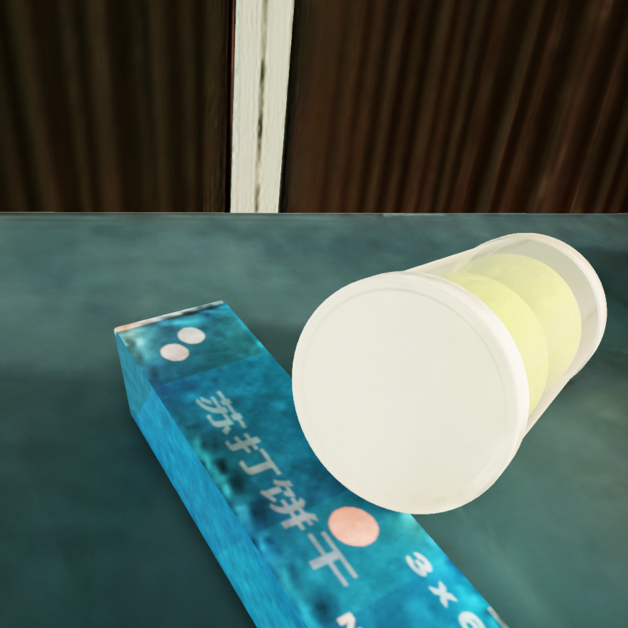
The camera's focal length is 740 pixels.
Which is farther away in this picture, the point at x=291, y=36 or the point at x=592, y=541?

the point at x=291, y=36

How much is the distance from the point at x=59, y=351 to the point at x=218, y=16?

~14.7 in

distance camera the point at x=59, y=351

~13.7 in

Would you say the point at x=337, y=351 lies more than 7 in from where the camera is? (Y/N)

Y

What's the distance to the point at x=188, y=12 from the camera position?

~23.3 in

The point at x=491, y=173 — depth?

~31.7 in

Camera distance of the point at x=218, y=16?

~23.9 in

